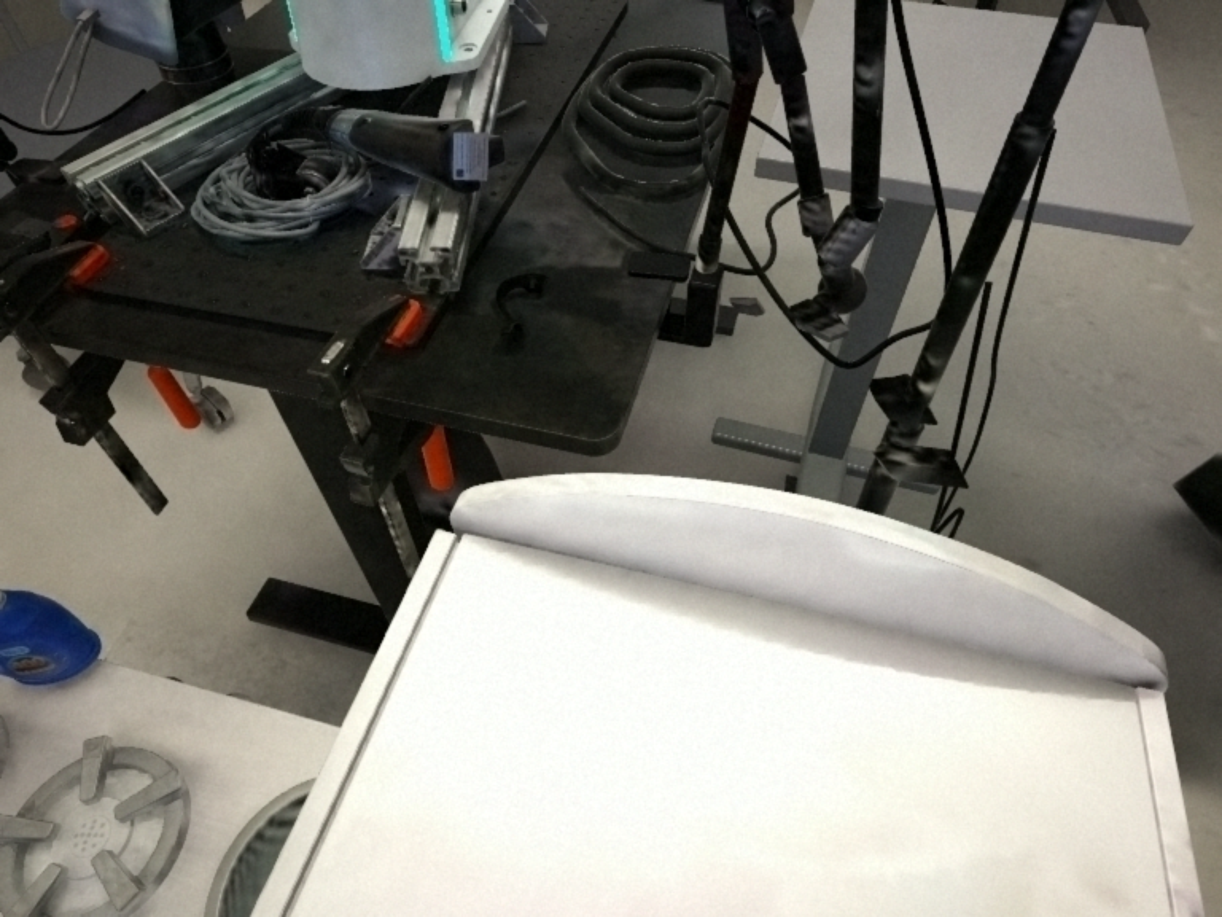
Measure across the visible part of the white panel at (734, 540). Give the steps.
Real span: about 21.9 cm
Endpoints: (476, 485), (1131, 626)
Apparent span = sqrt((1131 - 476)^2 + (626 - 485)^2) = 670 px
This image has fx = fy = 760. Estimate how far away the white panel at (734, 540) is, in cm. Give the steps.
Distance = focal length * real span / apparent span = 760 * 21.9 / 670 = 24.8 cm
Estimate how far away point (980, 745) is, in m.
0.239
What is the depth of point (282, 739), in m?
0.621
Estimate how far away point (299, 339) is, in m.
0.547
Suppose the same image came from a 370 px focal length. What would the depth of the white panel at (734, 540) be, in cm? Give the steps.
Distance = focal length * real span / apparent span = 370 * 21.9 / 670 = 12.1 cm
